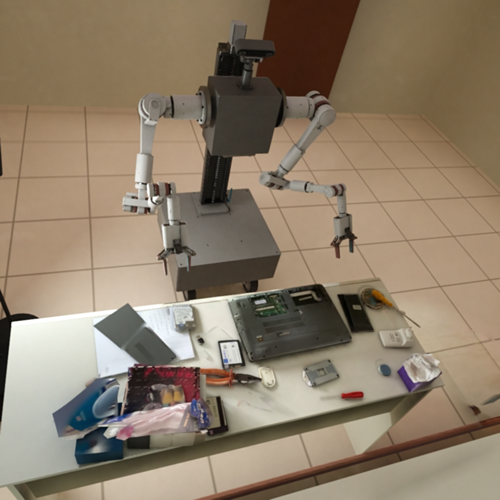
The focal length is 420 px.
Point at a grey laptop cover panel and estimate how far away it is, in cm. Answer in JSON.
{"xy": [122, 322], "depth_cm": 135.2}
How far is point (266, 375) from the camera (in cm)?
132.1
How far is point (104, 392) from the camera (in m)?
1.106
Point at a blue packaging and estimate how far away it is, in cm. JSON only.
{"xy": [86, 416], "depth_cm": 106.6}
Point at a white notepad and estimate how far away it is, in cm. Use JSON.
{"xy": [163, 319], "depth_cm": 139.1}
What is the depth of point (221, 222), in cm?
231.0
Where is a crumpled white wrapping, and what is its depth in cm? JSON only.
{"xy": [416, 367], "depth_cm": 133.8}
